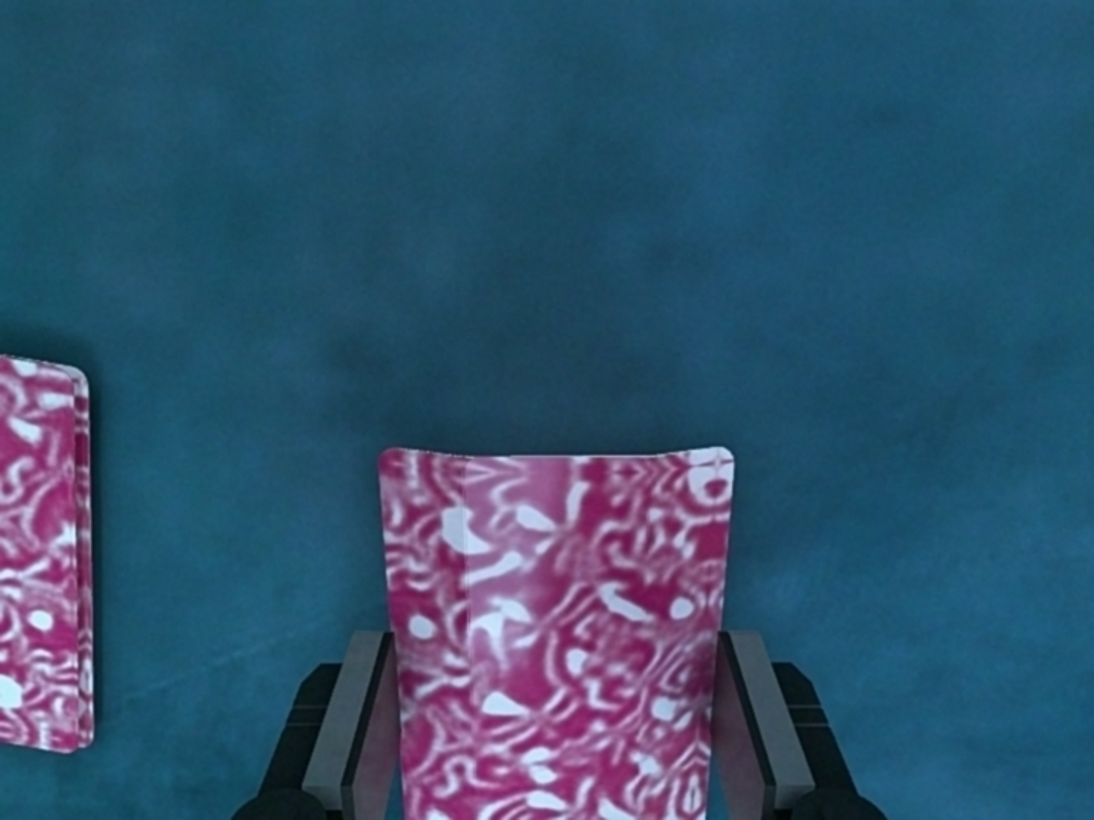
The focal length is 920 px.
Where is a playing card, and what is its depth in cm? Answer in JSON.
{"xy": [506, 629], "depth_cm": 14.8}
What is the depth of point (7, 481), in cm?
17.1
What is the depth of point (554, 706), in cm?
15.4
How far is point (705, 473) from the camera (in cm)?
14.1
